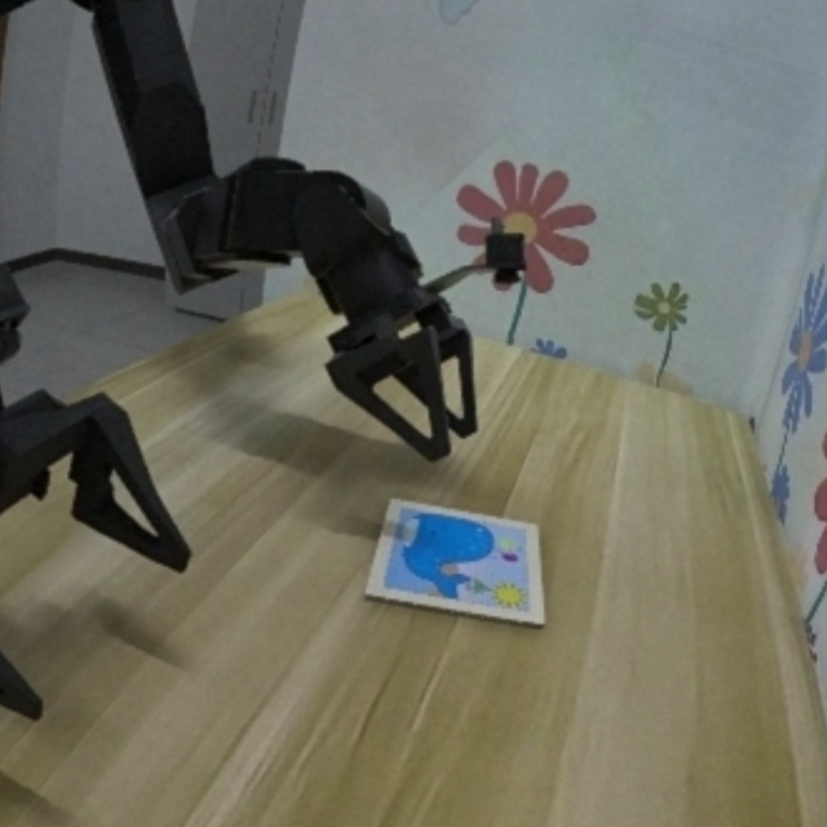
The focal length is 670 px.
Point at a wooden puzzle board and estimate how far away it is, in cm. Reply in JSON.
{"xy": [464, 607], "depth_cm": 39.2}
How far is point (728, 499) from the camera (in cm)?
60.9
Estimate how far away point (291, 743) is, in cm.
28.7
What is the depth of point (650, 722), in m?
0.35
